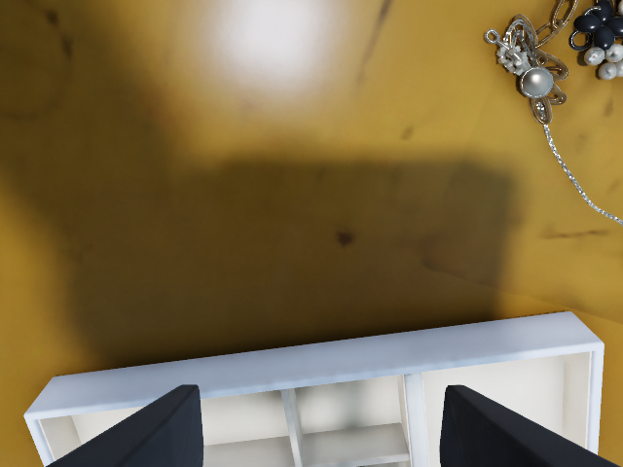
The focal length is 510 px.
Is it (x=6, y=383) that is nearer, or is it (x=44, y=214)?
(x=44, y=214)

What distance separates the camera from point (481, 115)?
0.588 feet

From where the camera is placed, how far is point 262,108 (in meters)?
0.177

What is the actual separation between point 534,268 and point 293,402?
0.108m

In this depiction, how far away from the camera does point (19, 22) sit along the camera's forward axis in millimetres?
167

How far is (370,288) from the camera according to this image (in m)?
0.201

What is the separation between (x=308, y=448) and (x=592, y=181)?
0.500 feet

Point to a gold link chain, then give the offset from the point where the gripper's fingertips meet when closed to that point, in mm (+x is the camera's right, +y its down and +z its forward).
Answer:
[557,29], offset (78, -96, 84)

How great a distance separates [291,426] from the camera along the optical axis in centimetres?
19.6

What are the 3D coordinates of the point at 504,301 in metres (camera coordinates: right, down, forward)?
(0.077, 0.027, 0.204)

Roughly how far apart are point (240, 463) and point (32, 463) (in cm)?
10.0

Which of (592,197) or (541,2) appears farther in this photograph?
(592,197)

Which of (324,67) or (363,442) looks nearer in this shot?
(324,67)

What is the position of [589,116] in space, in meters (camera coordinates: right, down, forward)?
(0.097, -0.041, 0.180)

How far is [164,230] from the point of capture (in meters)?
0.192

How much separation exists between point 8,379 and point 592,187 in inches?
9.68

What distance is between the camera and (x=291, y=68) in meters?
0.173

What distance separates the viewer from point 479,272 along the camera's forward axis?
0.200 m

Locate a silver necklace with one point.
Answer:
(541,82)
